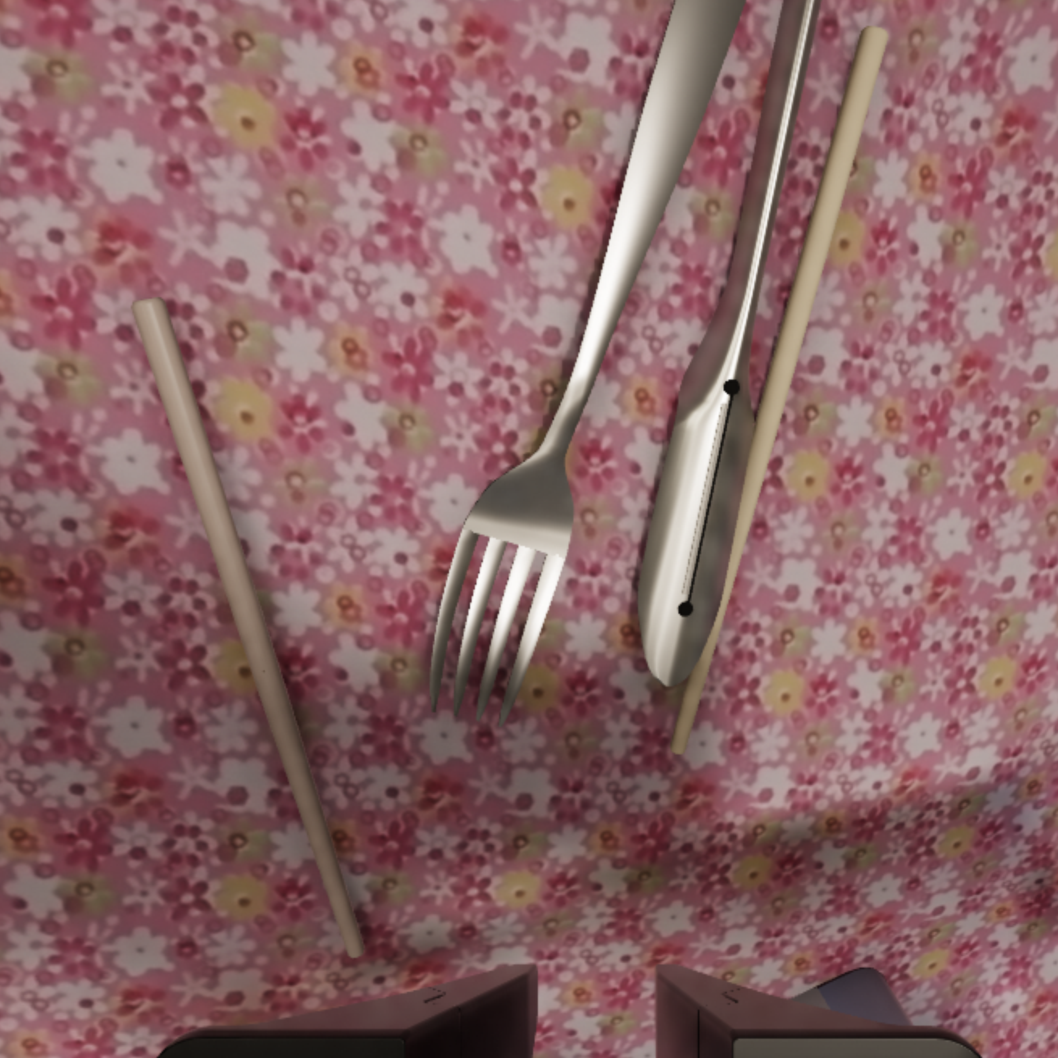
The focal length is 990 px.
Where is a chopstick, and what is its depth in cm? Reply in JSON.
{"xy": [869, 57], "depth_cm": 23.4}
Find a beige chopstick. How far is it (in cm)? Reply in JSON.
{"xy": [289, 737], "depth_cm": 23.8}
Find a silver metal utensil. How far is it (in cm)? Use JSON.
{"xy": [711, 406], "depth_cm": 24.2}
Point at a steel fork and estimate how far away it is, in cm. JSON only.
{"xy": [706, 7], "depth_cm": 22.2}
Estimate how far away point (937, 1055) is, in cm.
10.8
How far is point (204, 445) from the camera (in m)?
0.216
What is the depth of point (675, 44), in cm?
22.2
